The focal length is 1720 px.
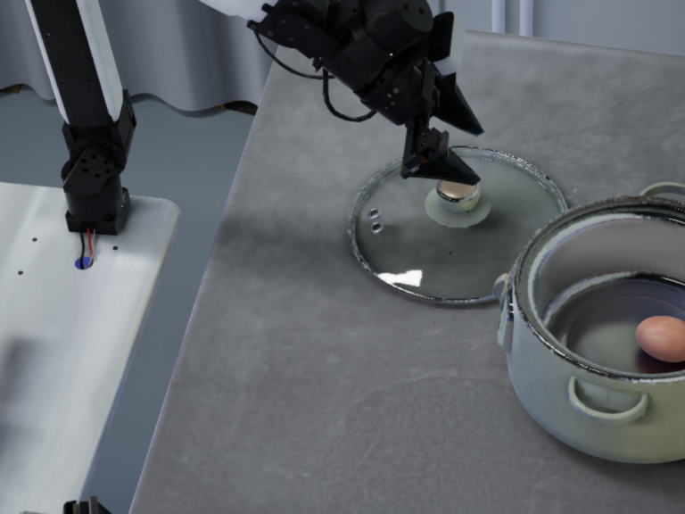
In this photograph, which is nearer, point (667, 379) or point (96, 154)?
point (667, 379)

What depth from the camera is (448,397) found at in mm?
1699

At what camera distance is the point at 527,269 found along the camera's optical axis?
163.7 cm

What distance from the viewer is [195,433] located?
168.7 cm

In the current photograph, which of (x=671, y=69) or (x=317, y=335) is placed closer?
(x=317, y=335)

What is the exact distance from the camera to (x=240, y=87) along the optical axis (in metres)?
3.138

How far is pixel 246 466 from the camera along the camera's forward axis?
65.16 inches

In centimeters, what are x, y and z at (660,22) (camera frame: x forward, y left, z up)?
(284.9, -52.6, 38.7)

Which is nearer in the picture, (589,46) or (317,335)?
(317,335)

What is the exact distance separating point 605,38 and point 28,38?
40.39 inches

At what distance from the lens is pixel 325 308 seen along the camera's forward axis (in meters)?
1.793

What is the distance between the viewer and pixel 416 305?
1.788m

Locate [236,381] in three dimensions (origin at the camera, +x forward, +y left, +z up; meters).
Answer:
(1.731, 0.106, -0.125)

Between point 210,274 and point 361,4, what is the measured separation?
359 mm

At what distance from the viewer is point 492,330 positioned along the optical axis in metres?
1.757

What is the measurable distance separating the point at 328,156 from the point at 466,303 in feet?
0.909

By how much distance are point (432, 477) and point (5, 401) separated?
43.5 cm
